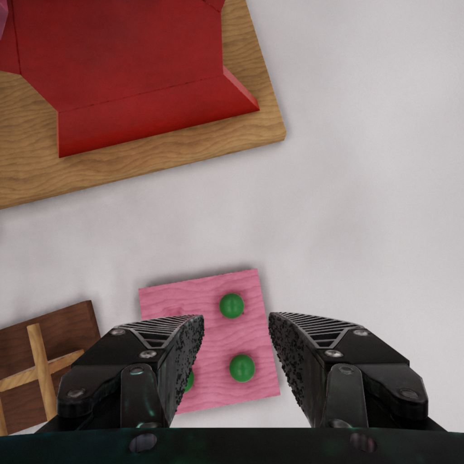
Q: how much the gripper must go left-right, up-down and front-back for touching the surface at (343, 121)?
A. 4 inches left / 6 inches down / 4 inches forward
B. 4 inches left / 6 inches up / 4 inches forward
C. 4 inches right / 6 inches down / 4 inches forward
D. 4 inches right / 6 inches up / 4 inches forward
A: D
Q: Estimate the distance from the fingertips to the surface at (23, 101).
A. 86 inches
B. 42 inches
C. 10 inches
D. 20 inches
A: C
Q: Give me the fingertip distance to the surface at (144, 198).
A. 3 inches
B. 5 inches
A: B
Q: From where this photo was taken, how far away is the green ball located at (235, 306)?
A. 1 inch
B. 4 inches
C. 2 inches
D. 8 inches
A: D
